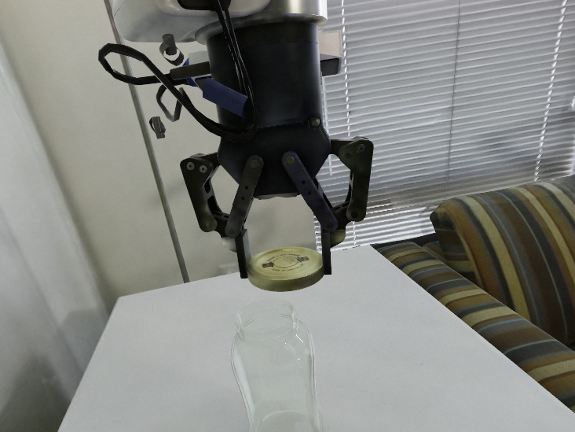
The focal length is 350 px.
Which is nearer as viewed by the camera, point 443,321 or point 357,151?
point 357,151

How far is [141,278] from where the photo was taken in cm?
115.4

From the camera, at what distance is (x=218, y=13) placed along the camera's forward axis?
0.183 meters

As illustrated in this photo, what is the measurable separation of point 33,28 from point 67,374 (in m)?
0.895

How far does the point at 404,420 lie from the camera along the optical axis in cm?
38.4

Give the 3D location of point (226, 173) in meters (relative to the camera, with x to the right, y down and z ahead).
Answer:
(-0.201, -0.125, 1.125)

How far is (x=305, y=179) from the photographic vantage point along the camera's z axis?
0.255m

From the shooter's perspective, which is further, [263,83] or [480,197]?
[480,197]

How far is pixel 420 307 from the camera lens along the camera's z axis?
1.925 ft

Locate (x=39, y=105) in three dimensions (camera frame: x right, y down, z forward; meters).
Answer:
(-0.693, -0.299, 0.961)

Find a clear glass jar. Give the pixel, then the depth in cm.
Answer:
(265, 353), 29.9 cm

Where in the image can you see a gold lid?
(309, 271)

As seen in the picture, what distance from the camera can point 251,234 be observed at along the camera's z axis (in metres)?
1.198

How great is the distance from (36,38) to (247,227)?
0.767m

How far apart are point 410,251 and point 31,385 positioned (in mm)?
914

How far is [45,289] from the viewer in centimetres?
81.1

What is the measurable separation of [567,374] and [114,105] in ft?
3.777

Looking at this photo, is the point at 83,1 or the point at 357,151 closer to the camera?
the point at 357,151

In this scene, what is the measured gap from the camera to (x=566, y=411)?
1.243ft
